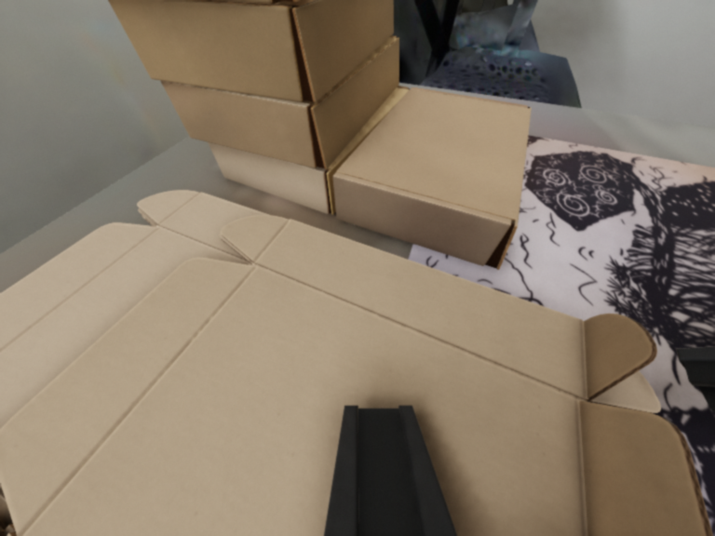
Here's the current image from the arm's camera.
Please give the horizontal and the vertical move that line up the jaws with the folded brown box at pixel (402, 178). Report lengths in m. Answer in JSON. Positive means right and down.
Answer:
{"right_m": 0.024, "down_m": -0.084}
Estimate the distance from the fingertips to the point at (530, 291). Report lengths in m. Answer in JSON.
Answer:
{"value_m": 0.143}
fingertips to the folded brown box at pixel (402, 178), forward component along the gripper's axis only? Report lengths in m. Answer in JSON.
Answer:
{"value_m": 0.125}
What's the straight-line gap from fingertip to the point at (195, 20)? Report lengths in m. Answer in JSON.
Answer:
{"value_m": 0.223}
